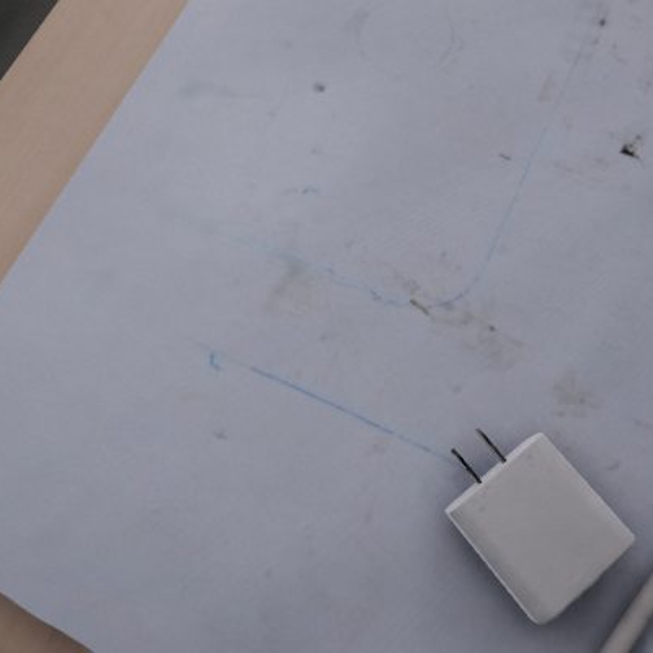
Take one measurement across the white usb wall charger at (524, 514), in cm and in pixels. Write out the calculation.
True size: about 4.6 cm
Edge pixels: (480, 554), (575, 470)
Size in the image = sqrt((575 - 480)^2 + (554 - 470)^2) = 127 px
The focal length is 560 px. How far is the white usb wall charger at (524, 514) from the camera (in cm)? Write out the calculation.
Distance = focal length * true size / size in the image = 560 * 4.6 / 127 = 20.3 cm
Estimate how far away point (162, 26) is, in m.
0.326
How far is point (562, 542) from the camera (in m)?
0.196
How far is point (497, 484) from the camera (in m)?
0.203
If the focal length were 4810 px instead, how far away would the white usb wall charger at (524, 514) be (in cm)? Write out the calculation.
Distance = focal length * true size / size in the image = 4810 * 4.6 / 127 = 174.2 cm
